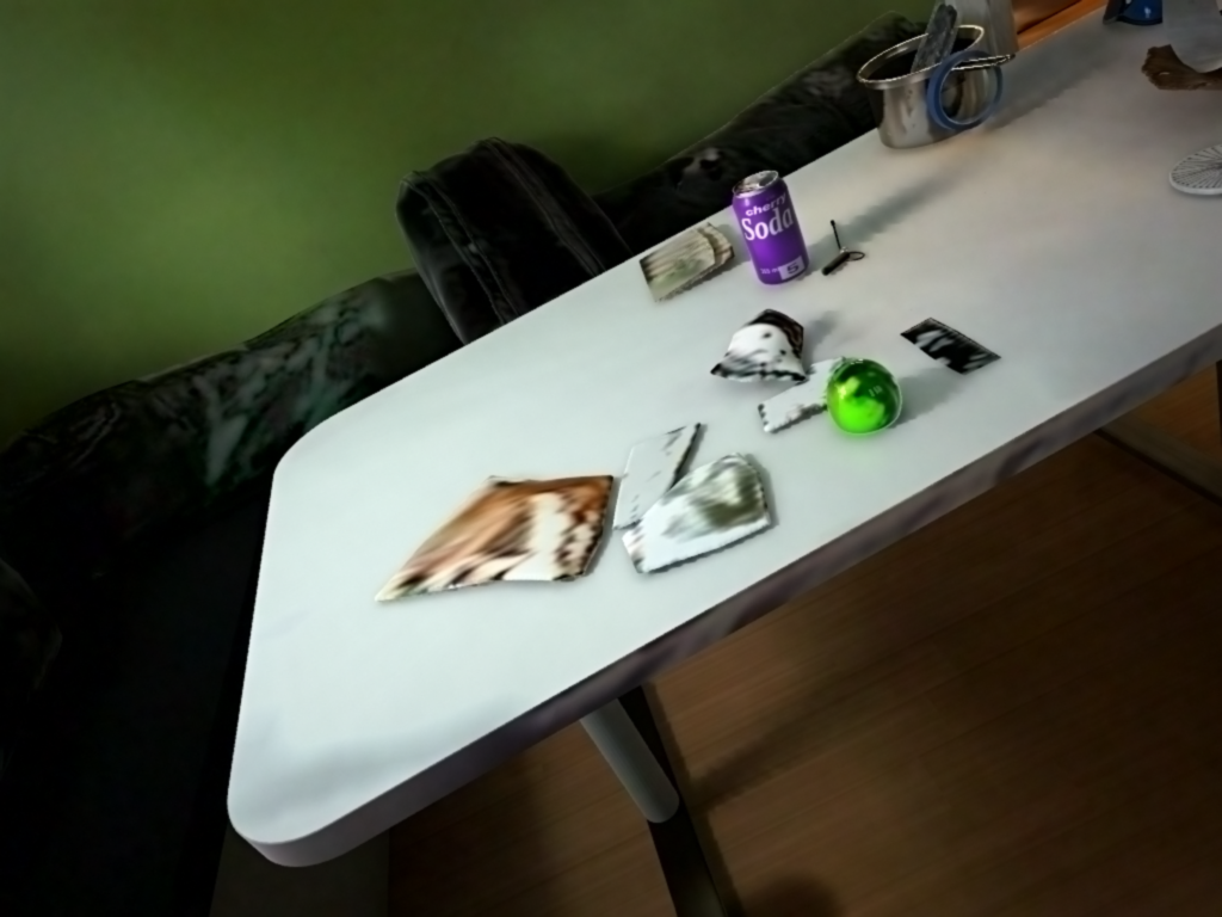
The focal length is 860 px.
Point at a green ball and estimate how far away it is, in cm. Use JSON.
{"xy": [875, 391], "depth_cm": 73.3}
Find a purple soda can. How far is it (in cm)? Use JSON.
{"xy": [760, 207], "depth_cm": 98.6}
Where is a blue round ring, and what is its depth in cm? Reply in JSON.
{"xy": [992, 77], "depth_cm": 111.7}
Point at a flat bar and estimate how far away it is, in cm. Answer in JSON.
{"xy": [934, 343], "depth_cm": 81.7}
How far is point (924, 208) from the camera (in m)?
1.053
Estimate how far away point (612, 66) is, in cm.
175.1
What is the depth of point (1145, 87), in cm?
106.6
